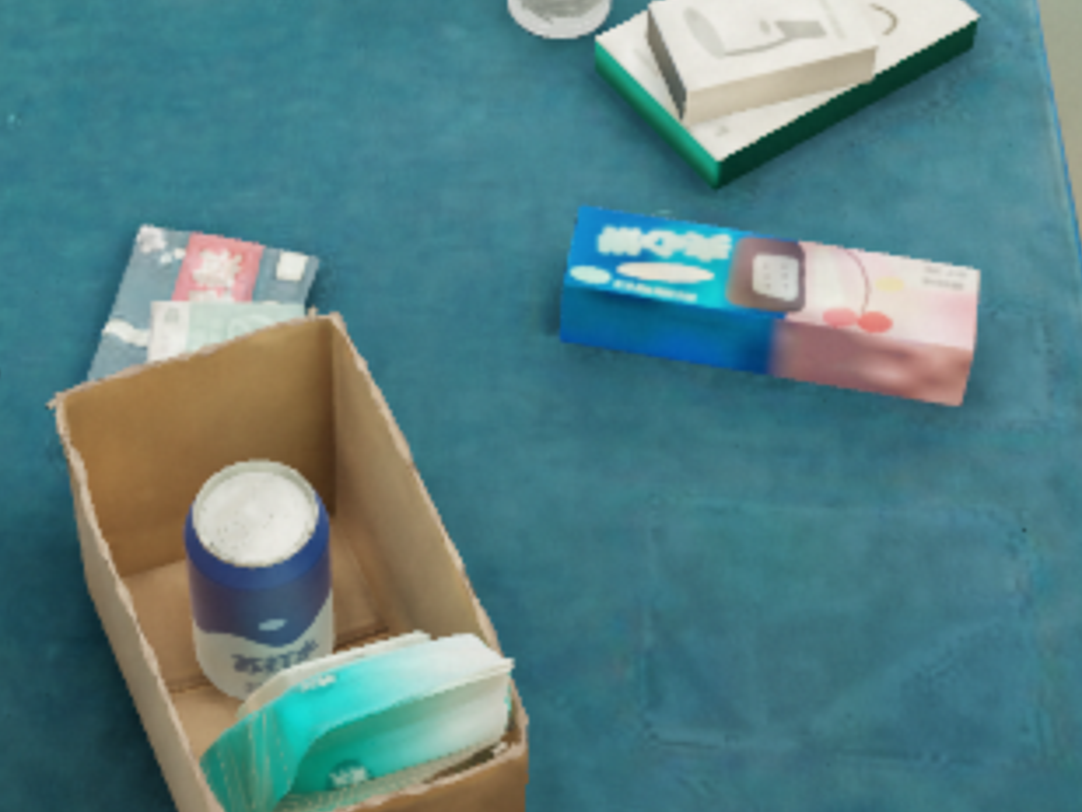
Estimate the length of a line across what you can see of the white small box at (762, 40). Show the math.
True size ≈ 11.5 cm
Endpoints: (658, 66), (862, 17)
Size in the image = √((862 - 658)² + (66 - 17)²) = 210 px
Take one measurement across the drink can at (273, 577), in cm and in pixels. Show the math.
True size ≈ 6.3 cm
Endpoints: (189, 585), (332, 573)
Size in the image = √((332 - 189)² + (585 - 573)²) = 144 px
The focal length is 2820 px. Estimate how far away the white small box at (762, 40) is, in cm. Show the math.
Distance from the camera = focal length · true size / size in the image = 2820 · 11.5 / 210 = 154.4 cm
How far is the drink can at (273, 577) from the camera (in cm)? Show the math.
Distance from the camera = focal length · true size / size in the image = 2820 · 6.3 / 144 = 123.4 cm
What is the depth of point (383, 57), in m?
1.58
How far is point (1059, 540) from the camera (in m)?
1.37
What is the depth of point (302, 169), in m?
1.53
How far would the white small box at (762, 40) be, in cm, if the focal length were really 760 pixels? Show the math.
Distance from the camera = focal length · true size / size in the image = 760 · 11.5 / 210 = 41.6 cm
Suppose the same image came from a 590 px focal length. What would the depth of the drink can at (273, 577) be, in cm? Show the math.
Distance from the camera = focal length · true size / size in the image = 590 · 6.3 / 144 = 25.8 cm
